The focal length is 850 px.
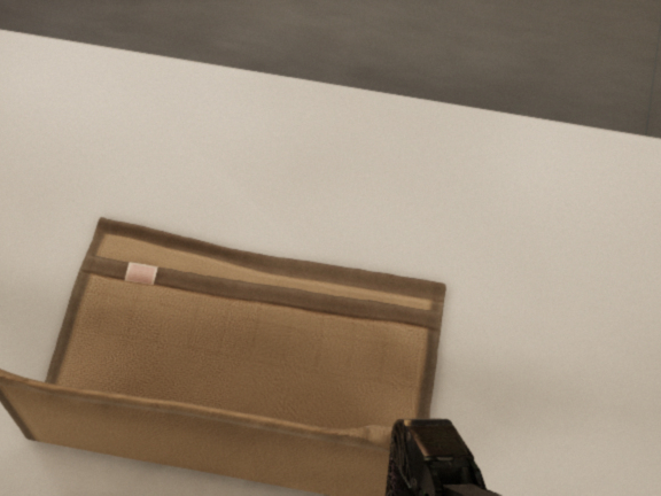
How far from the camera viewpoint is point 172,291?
0.76 metres

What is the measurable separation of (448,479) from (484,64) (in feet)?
4.77

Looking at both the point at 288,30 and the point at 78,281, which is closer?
the point at 78,281

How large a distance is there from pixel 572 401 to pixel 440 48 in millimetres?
1194

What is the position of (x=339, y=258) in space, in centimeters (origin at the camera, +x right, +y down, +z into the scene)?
(0.8, 1.0, 76.9)

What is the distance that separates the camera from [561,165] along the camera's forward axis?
792 millimetres

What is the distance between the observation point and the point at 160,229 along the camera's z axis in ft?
2.58

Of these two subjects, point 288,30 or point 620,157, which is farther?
point 288,30

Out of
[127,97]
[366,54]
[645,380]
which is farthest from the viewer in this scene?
[366,54]

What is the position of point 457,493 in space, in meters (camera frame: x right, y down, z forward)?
(0.058, 0.111, 0.387)

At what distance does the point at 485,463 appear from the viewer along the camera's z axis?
2.301 ft

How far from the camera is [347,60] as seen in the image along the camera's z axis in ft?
5.84

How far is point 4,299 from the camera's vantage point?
30.23 inches

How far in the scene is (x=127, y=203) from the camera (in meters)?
0.80

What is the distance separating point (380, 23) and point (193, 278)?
1.19 m

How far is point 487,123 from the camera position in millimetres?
811

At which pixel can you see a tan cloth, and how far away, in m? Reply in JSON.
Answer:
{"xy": [298, 382], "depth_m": 0.724}

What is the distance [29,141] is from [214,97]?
0.618ft
